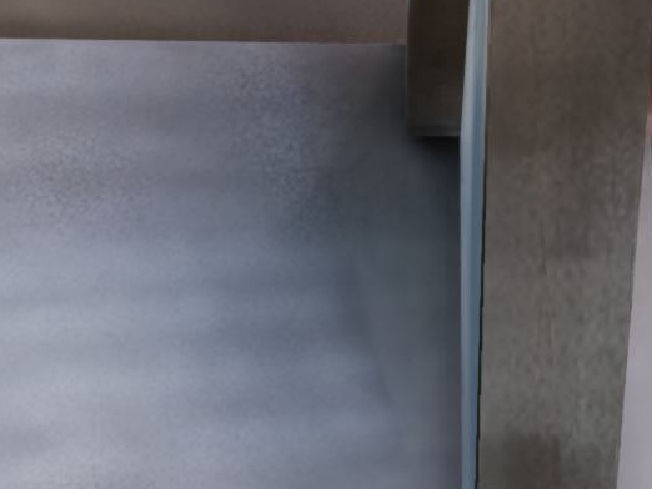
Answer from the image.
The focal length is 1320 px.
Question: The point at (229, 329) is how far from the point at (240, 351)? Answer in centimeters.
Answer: 0.5 cm.

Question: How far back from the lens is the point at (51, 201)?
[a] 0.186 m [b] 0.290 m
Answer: [b] 0.290 m

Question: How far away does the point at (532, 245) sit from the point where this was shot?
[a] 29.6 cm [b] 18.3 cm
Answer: [b] 18.3 cm

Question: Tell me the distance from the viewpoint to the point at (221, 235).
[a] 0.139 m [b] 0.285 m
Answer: [b] 0.285 m

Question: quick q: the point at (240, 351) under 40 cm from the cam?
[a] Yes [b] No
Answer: [a] Yes

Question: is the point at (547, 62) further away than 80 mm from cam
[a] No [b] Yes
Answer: [b] Yes

